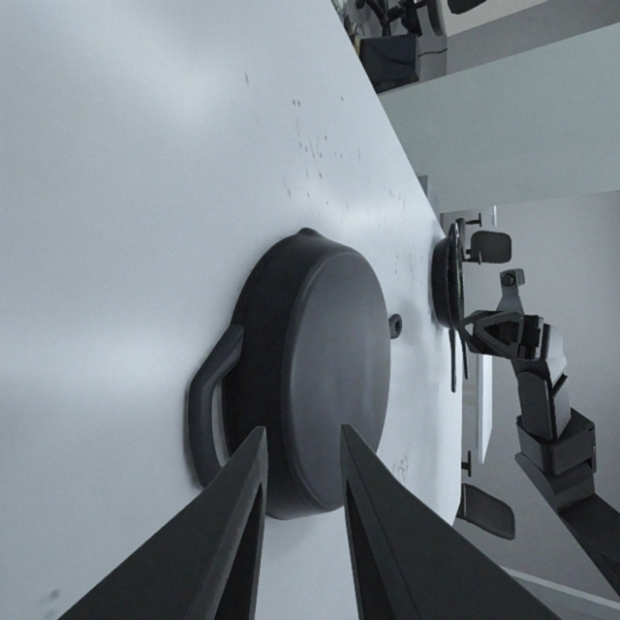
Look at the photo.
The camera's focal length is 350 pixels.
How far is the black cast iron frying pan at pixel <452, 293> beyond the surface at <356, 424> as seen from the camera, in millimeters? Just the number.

431

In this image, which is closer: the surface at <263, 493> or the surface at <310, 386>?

surface at <263, 493>

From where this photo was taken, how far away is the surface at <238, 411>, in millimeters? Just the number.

194

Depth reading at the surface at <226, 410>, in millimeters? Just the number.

194

